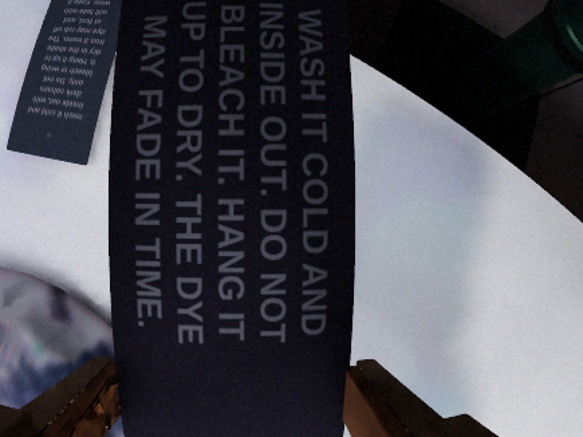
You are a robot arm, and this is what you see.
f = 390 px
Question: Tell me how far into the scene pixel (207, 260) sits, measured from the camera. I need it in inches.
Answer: 2.8 in

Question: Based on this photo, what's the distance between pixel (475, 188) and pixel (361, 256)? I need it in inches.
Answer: 3.2 in

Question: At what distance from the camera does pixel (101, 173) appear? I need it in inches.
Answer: 7.5 in

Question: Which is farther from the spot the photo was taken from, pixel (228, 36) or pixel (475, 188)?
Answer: Pixel (475, 188)

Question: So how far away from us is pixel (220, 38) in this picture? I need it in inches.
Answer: 2.7 in

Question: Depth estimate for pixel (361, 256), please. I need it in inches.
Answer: 8.0 in

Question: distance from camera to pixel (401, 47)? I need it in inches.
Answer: 35.2 in

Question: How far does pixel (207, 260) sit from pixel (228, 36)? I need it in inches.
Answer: 1.7 in

